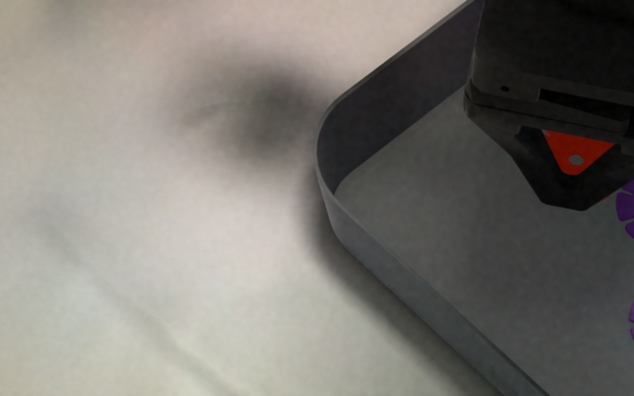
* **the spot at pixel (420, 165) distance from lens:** 74.1 centimeters
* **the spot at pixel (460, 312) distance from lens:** 71.3 centimeters
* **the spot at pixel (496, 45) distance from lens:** 63.1 centimeters
